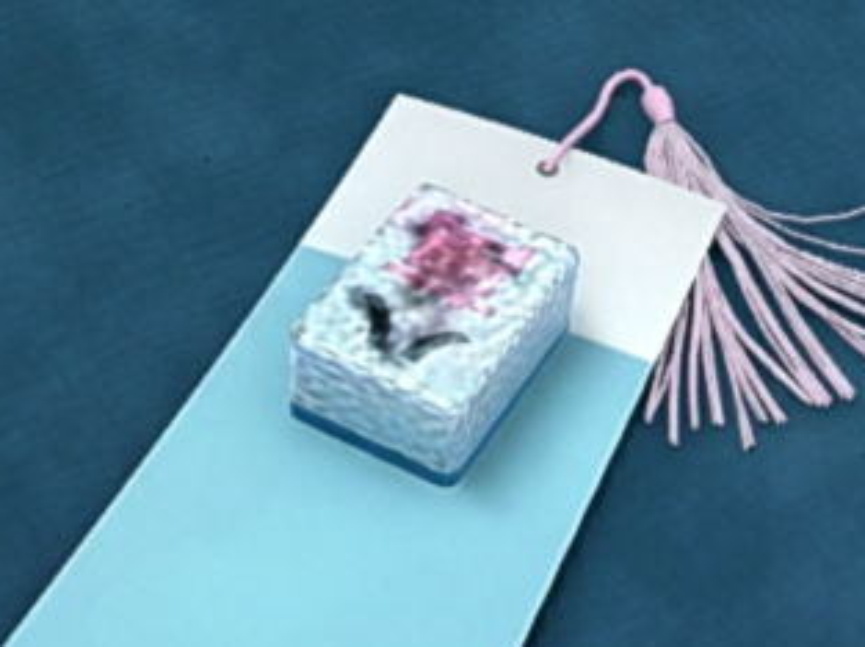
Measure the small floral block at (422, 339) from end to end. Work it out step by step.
True size ~ 4.7 cm
Opposite edges: (348, 442), (512, 218)
Apparent size = sqrt((512 - 348)**2 + (442 - 218)**2) = 278 px
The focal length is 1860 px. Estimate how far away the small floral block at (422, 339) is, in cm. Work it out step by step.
Distance from the camera = focal length * true size / apparent size = 1860 * 4.7 / 278 = 31.4 cm
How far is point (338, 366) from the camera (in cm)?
29.6
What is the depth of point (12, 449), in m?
0.30
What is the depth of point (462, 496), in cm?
30.3
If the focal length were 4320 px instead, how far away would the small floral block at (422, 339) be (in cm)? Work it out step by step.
Distance from the camera = focal length * true size / apparent size = 4320 * 4.7 / 278 = 73.0 cm
